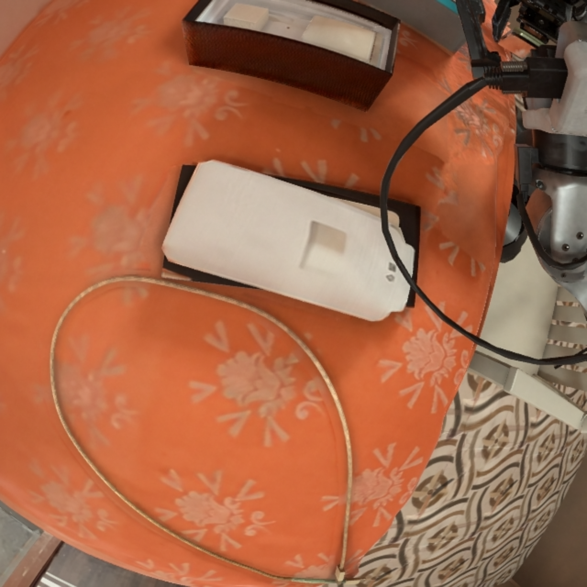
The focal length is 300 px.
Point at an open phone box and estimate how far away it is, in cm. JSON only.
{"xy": [355, 89], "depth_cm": 22.1}
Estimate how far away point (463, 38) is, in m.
0.236
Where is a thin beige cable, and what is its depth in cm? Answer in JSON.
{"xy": [257, 310], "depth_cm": 22.9}
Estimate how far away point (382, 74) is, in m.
0.192
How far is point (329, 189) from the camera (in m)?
0.233
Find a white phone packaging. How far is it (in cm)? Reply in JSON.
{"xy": [211, 227], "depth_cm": 20.7}
